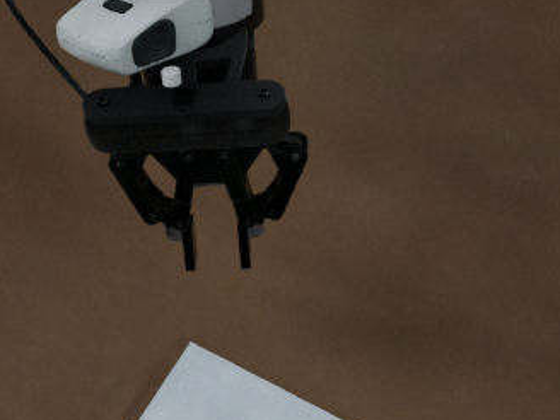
Operator: What depth would a depth sensor at the camera report for the surface at (123, 214) (cm)? Digits only.
Robot: 106.4
Operator: Please estimate how far the surface at (123, 214) lies from the surface at (525, 195). In cm, please. Digits only.
Robot: 40.2
Operator: The surface at (123, 309) and the surface at (19, 403): distance (cm)? Digits only.
Robot: 13.2
Operator: depth from camera for the surface at (431, 217)
In cm, please. Digits only.
Robot: 105.0
